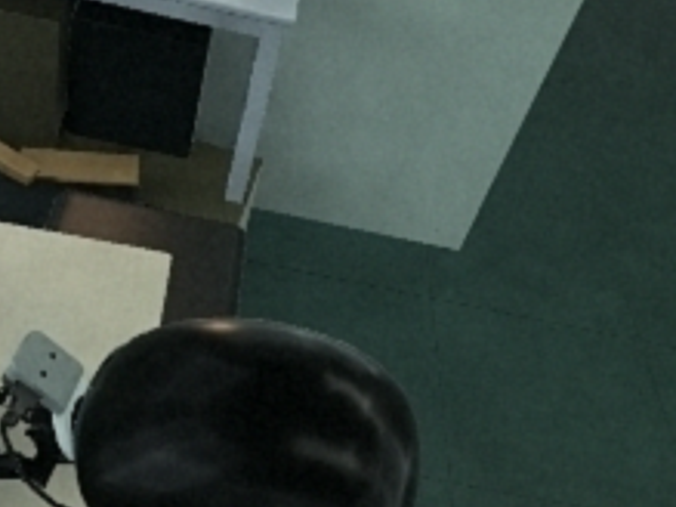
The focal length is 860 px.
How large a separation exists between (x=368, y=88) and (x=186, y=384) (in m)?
1.96

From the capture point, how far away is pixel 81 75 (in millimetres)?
1937

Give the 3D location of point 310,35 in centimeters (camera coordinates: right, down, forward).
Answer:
(-7.2, -51.1, 212.5)

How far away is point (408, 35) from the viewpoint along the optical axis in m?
2.13

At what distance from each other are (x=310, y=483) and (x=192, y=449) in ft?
0.14

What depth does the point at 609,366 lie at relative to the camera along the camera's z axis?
2338 mm

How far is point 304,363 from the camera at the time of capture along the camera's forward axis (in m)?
0.33

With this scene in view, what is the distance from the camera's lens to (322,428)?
0.31m

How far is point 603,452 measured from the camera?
2.09 metres

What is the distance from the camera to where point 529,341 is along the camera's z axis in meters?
2.33

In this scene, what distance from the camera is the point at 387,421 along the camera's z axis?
0.33m

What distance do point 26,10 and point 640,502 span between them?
1736 mm

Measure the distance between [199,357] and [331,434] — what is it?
60 millimetres

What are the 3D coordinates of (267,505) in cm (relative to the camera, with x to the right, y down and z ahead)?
(-2.5, 9.0, 30.0)

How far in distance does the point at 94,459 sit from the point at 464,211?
219.7cm

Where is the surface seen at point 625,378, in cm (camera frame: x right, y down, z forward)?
(74.6, 33.4, 231.7)

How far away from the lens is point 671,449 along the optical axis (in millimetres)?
2162
